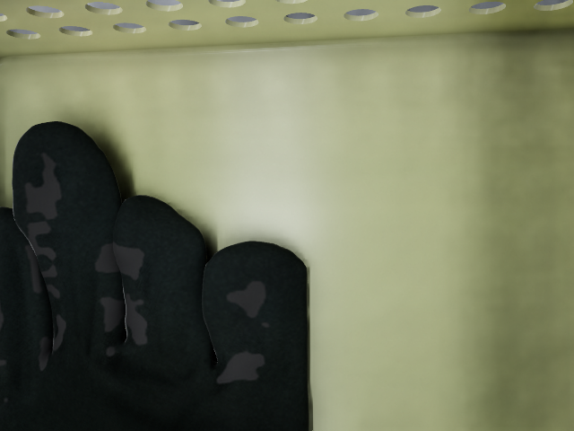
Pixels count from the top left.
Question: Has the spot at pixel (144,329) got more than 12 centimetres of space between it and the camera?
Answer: Yes

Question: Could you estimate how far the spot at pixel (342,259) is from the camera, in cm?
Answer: 18 centimetres

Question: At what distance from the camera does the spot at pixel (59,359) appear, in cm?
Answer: 18 centimetres

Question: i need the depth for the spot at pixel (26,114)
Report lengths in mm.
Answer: 186 millimetres

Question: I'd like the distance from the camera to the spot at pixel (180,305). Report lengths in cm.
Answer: 17 centimetres

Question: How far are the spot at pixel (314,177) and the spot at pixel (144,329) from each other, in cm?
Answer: 6 centimetres

